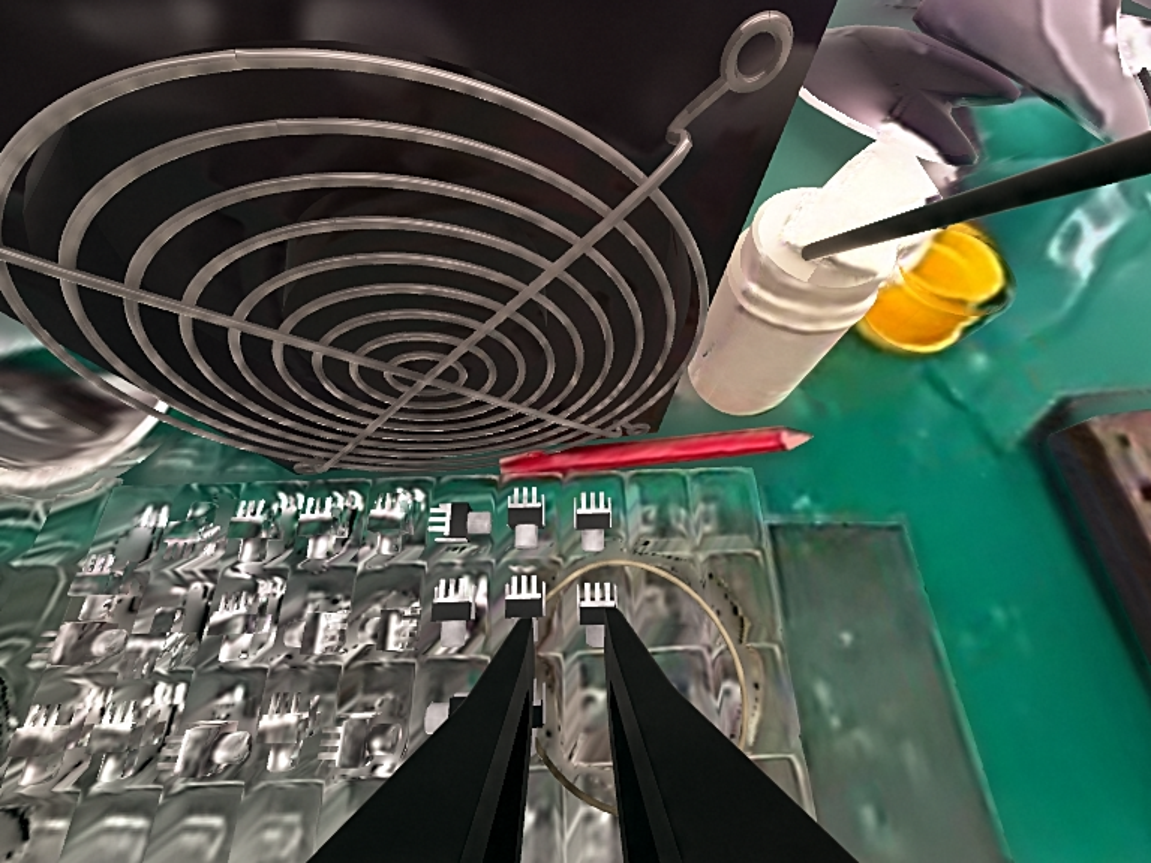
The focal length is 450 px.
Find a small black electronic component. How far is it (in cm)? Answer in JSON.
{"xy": [525, 522], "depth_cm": 12.7}
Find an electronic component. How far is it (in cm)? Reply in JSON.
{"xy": [93, 639], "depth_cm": 11.7}
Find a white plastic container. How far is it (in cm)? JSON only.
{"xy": [802, 304], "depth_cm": 10.5}
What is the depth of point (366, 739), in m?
0.107
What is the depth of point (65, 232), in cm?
5.5
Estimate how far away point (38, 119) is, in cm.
4.4
